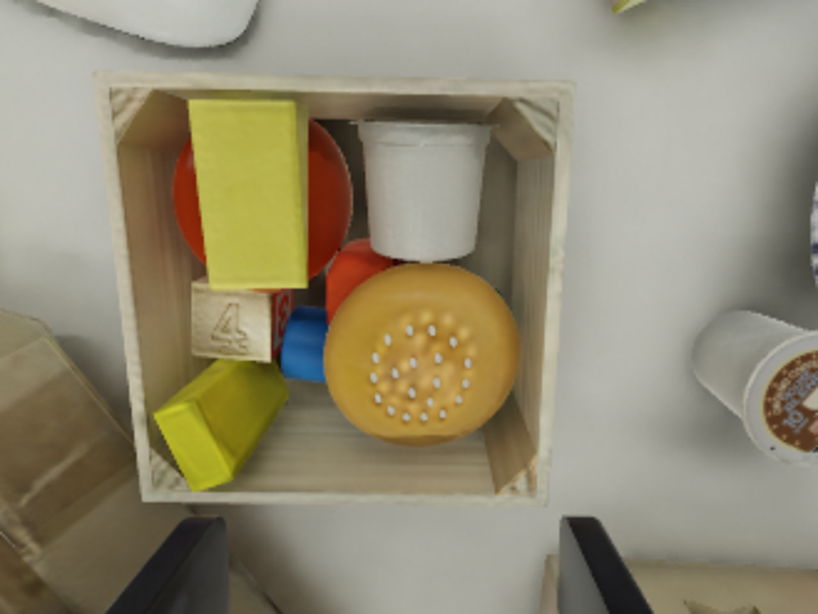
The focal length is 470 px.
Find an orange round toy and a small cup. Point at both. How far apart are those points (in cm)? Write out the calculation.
Orange round toy: pixel (443, 329), depth ~ 15.3 cm
Small cup: pixel (764, 356), depth ~ 15.9 cm
Difference in the image plane ~ 10.9 cm
Depth difference = 15.9 - 15.3 = 0.6 cm
Distance = sqrt(difference in the image plane**2 + depth difference**2) = sqrt(10.9**2 + 0.6**2) = 10.9 cm
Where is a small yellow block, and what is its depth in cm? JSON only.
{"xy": [200, 416], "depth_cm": 14.5}
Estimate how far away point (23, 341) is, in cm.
17.0
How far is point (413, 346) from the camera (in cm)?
15.2
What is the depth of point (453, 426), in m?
0.17
